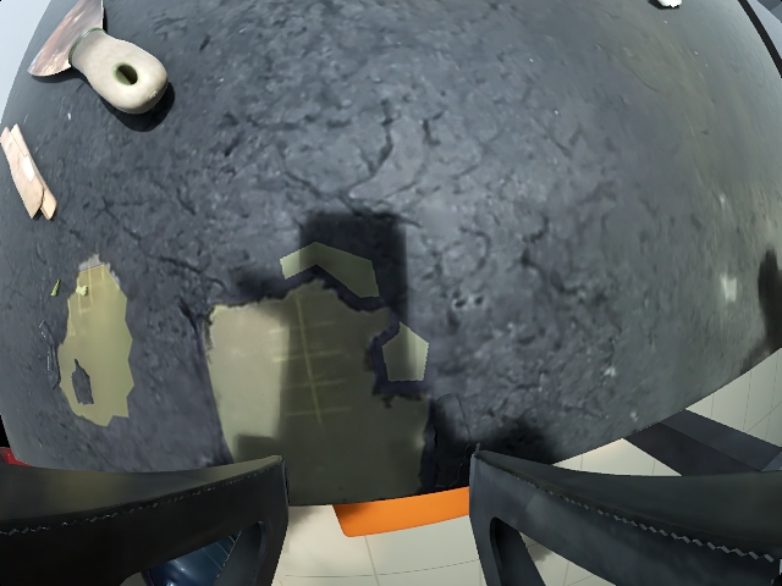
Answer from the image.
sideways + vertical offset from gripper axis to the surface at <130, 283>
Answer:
103 mm to the left and 46 mm up.
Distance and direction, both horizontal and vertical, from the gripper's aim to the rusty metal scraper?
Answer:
135 mm to the left and 155 mm up.
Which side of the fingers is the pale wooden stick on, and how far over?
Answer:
197 mm to the left.
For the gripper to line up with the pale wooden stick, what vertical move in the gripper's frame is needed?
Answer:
103 mm up.
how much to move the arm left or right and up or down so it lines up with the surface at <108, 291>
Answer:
118 mm to the left and 43 mm up.
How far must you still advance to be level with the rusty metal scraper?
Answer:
20 mm.
